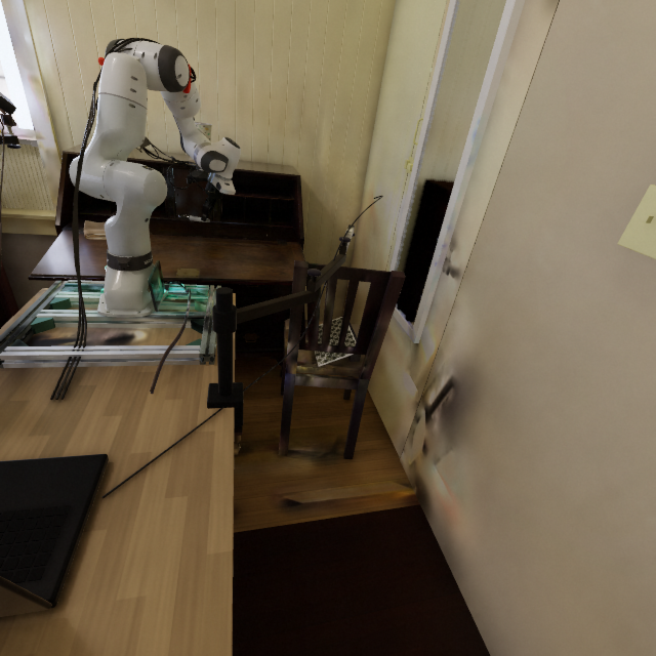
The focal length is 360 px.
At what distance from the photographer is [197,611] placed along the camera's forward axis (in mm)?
497

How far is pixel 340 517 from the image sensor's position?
1441 millimetres

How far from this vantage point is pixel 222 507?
0.63 metres

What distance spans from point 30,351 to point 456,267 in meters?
1.25

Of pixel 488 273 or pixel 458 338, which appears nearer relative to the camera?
pixel 488 273

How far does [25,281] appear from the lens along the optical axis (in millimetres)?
2022

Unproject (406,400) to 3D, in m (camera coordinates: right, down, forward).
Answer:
(0.354, 0.326, 1.644)

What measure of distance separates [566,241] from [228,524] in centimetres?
93.1

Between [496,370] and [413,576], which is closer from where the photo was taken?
[496,370]

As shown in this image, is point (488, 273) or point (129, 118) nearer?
point (129, 118)

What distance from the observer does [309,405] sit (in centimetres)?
195.1

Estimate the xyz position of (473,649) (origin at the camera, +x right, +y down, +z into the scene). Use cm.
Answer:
(45.1, 99.8, 113.0)

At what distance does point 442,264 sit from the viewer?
4.417ft

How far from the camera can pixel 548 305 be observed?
0.90m

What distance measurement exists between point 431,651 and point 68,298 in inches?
60.27

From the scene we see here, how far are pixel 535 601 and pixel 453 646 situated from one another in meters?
0.36

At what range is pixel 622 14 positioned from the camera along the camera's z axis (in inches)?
28.56
